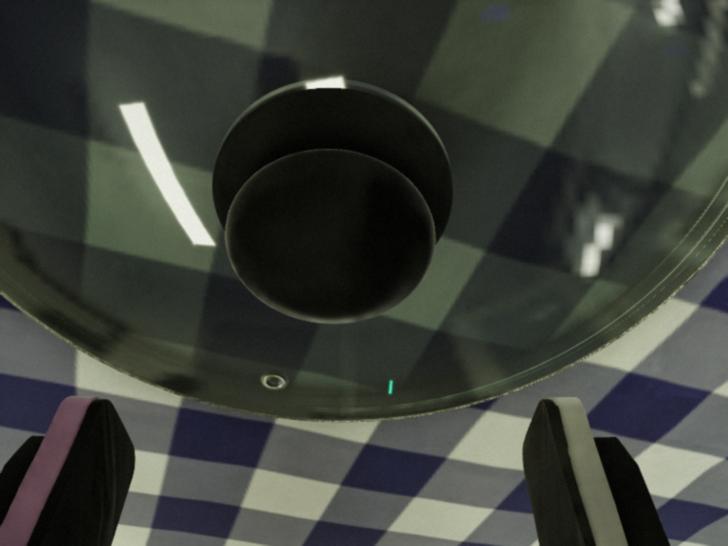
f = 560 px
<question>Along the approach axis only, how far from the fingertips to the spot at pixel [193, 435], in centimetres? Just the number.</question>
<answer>8.1</answer>
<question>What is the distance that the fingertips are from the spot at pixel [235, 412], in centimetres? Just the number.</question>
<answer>15.5</answer>
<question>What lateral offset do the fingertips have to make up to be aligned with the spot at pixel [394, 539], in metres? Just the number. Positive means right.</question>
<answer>+0.025</answer>
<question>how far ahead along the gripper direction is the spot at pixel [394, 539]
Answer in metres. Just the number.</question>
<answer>0.083</answer>
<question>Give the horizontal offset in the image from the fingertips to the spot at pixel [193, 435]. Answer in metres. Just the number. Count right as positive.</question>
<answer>-0.073</answer>
